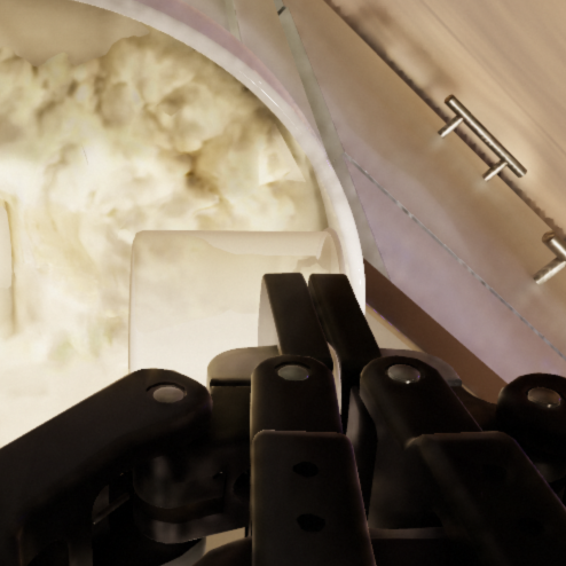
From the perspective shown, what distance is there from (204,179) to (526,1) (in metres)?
1.10

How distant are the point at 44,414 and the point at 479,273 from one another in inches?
14.26

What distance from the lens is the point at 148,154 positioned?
0.21 m

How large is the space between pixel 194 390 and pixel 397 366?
3.0 centimetres

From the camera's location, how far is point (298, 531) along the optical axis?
92 millimetres

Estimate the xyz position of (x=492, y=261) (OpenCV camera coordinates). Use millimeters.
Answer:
(140, -15, 628)

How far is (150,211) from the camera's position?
212 mm

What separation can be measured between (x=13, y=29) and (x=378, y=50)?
42.15 inches

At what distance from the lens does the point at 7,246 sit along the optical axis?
235 mm

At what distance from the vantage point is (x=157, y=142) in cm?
20.8

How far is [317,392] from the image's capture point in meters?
0.12

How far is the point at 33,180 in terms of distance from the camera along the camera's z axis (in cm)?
20.2

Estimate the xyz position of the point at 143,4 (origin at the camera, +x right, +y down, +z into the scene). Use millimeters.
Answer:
(-27, -54, 173)

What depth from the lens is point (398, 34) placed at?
1210 millimetres

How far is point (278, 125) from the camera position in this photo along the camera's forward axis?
0.21 m

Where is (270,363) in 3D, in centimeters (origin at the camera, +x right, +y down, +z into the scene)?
(-0.2, 1.2, 13.1)

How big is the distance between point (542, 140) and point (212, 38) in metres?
1.21

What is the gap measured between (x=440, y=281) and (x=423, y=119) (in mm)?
534
